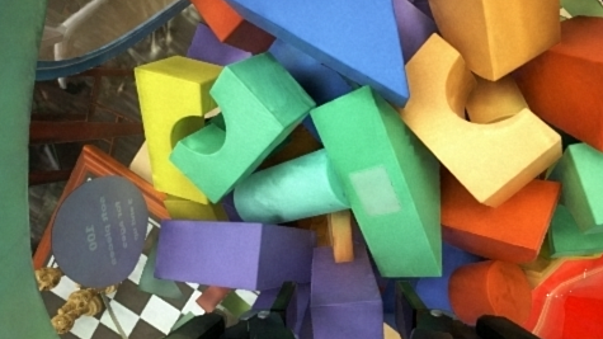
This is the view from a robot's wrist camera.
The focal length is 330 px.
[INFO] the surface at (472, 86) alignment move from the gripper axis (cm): right by 6.8; up by 11.0
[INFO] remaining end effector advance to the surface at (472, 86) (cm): 1.7
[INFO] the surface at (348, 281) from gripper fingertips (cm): 2.0
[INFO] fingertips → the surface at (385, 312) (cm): 4.3
